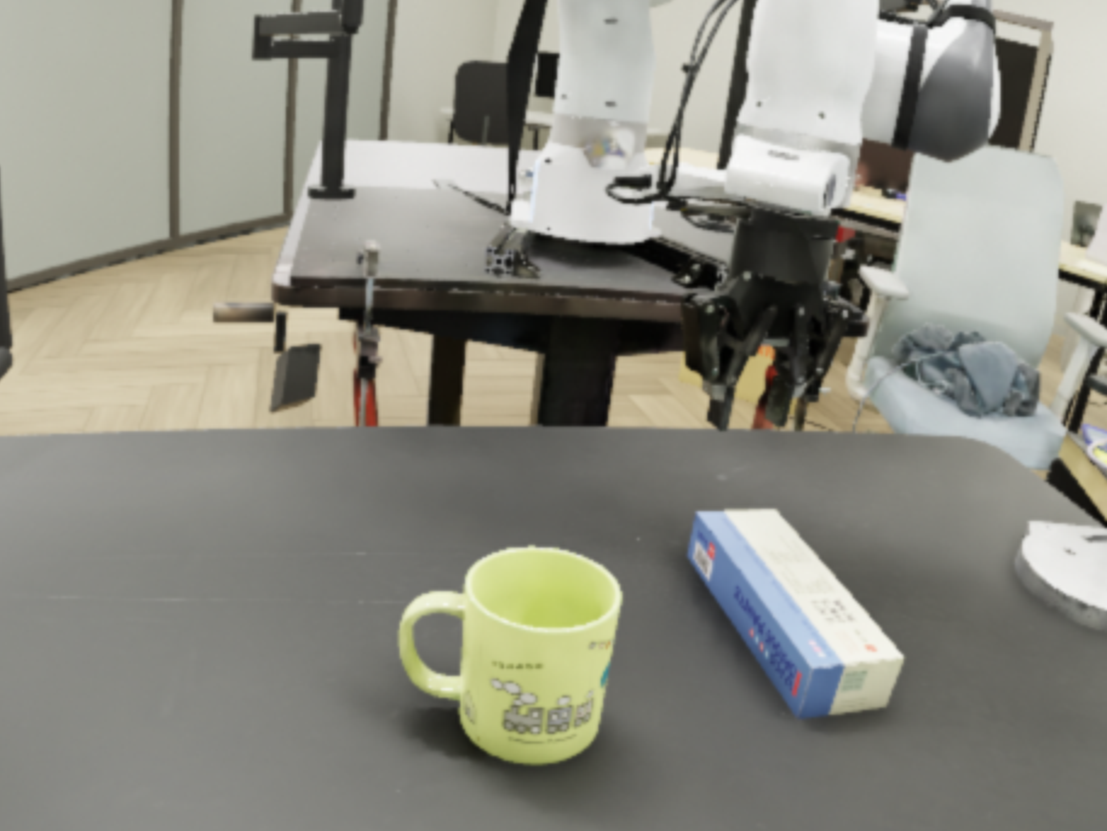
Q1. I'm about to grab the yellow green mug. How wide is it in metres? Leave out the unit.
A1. 0.12

